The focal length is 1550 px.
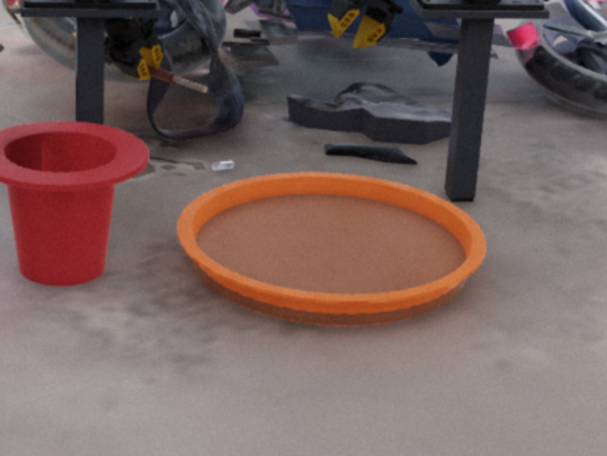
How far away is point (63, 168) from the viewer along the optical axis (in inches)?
90.92

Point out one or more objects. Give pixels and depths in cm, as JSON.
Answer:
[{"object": "orange round basin", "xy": [298, 274], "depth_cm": 225.6}, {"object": "red bucket", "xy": [63, 198], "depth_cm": 216.7}, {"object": "dark grey slab", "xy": [387, 122], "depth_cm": 282.5}]

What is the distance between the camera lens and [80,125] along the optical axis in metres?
2.32

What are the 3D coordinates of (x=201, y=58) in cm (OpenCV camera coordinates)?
(-18.5, -30.7, 281.1)

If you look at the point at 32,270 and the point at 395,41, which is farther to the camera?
the point at 395,41

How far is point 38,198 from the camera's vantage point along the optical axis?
2169mm

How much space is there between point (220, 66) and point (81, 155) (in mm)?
600

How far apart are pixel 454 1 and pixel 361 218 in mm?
373

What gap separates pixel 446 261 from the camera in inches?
91.52

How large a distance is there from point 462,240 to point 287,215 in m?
0.28

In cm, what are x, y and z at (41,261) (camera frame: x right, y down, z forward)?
(-37.4, 4.8, 222.2)

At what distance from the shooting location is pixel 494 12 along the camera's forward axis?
2454 mm

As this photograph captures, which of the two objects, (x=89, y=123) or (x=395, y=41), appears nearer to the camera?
(x=89, y=123)

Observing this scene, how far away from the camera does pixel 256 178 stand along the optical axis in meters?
2.51

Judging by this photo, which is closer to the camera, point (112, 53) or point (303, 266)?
point (303, 266)

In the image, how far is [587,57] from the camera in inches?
122.39

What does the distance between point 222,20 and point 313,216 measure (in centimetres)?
59.4

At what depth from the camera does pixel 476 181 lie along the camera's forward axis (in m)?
2.59
